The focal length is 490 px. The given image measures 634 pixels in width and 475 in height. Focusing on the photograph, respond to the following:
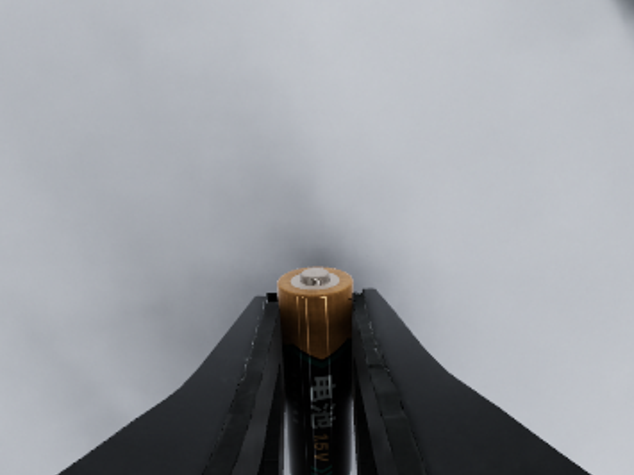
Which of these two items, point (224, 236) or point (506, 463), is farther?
point (224, 236)

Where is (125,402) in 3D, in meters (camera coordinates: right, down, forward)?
(-0.052, 0.048, 0.127)

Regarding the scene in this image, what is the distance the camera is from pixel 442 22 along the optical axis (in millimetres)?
94

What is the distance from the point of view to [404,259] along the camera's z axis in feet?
0.364

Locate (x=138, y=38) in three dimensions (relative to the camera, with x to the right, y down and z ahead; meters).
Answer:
(-0.039, -0.042, 0.095)

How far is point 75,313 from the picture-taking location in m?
0.118

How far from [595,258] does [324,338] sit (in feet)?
0.241

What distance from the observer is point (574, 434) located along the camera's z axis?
0.131 m

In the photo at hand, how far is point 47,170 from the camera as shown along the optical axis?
105mm

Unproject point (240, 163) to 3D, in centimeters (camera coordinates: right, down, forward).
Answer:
(-1.7, -1.6, 10.4)

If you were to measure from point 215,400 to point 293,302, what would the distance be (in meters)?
0.031

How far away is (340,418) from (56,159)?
8.6 centimetres

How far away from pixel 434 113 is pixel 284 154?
0.109ft

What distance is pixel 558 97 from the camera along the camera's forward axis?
0.324ft

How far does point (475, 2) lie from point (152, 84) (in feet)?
0.238

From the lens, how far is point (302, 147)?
103 mm

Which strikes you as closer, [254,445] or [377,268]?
[254,445]

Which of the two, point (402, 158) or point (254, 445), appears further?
point (402, 158)

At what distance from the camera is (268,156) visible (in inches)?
4.07

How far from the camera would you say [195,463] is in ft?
0.150
